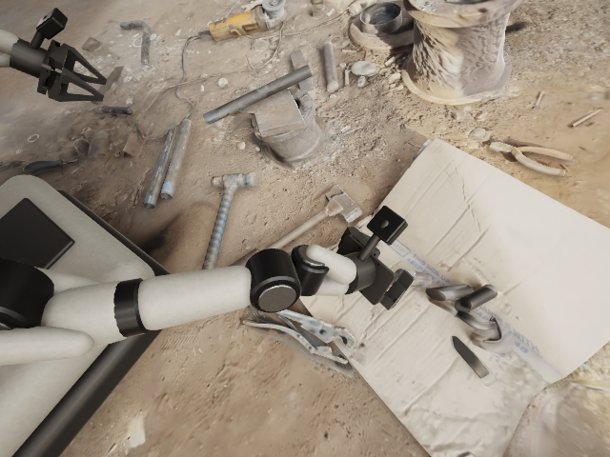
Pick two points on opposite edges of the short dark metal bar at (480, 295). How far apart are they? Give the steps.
Actual size ≈ 6.9 cm
Opposite edges: (456, 309), (495, 288)
Apparent size = √((495 - 456)² + (309 - 288)²) = 44 px
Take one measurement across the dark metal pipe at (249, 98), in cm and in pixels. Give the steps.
Actual size ≈ 27.7 cm
Opposite edges: (204, 120), (310, 70)
Apparent size = √((310 - 204)² + (120 - 70)²) = 117 px
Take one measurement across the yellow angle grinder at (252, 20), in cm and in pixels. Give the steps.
Actual size ≈ 28.1 cm
Opposite edges: (212, 38), (283, 7)
Apparent size = √((283 - 212)² + (38 - 7)²) = 77 px
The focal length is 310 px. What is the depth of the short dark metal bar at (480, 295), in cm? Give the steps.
Depth = focal length · actual size / apparent size = 310 · 6.9 / 44 = 48.6 cm
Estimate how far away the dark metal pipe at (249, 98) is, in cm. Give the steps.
Depth = focal length · actual size / apparent size = 310 · 27.7 / 117 = 73.4 cm
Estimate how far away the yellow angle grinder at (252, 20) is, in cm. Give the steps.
Depth = focal length · actual size / apparent size = 310 · 28.1 / 77 = 113.1 cm
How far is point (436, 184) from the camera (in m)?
0.59
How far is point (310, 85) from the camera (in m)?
0.88
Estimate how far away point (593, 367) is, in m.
0.45
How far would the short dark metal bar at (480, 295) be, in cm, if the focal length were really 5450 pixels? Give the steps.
Depth = focal length · actual size / apparent size = 5450 · 6.9 / 44 = 854.7 cm
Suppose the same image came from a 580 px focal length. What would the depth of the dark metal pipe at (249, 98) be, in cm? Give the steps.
Depth = focal length · actual size / apparent size = 580 · 27.7 / 117 = 137.3 cm
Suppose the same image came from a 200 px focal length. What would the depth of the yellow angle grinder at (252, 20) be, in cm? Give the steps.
Depth = focal length · actual size / apparent size = 200 · 28.1 / 77 = 73.0 cm
